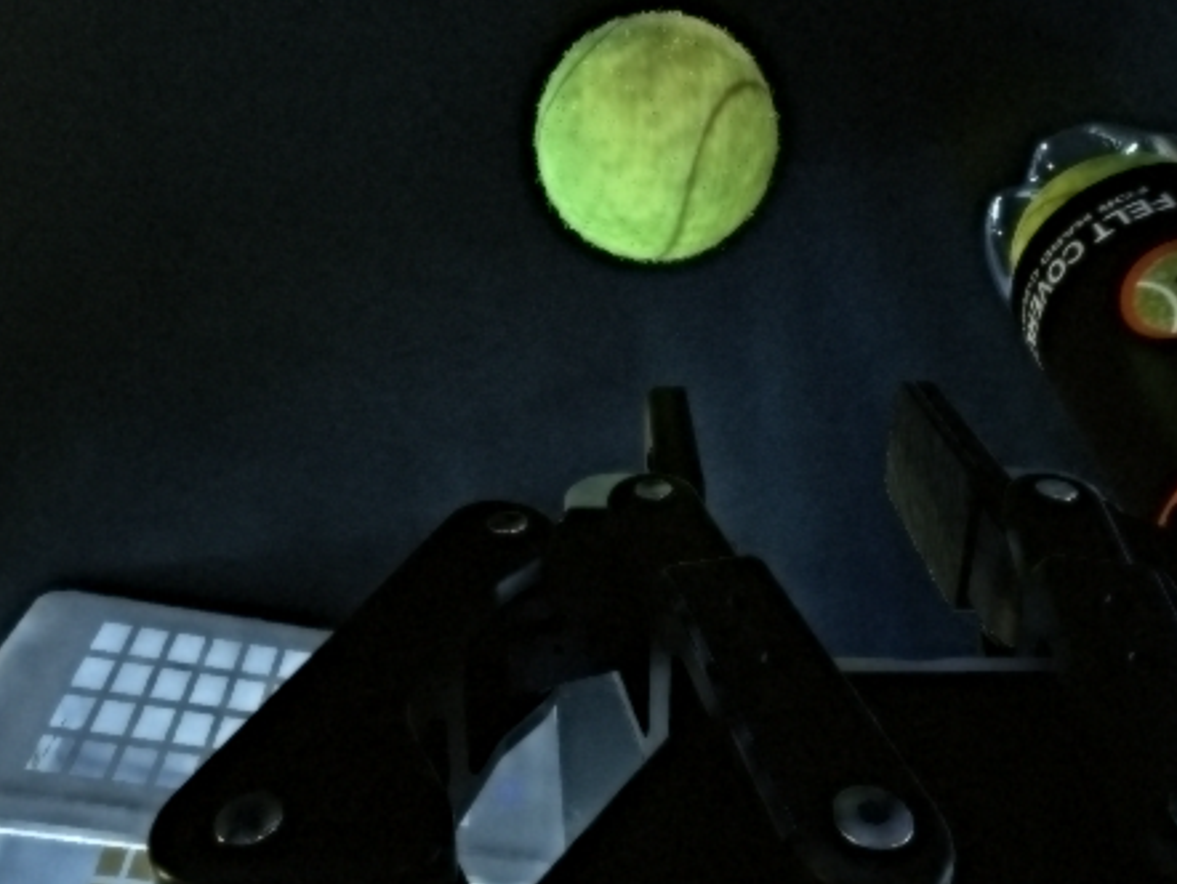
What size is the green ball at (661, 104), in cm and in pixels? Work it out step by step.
Actual span ≈ 6.6 cm
Edge pixels: (636, 259), (677, 13)
Span in pixels = √((677 - 636)² + (259 - 13)²) = 249 px
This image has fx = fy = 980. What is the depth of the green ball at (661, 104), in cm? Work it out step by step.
Distance from the camera = focal length × actual span / span in pixels = 980 × 6.6 / 249 = 26.0 cm
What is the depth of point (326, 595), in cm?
45.4
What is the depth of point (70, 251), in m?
0.342
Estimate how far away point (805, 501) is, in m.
0.417
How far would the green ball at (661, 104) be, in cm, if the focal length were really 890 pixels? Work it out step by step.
Distance from the camera = focal length × actual span / span in pixels = 890 × 6.6 / 249 = 23.6 cm
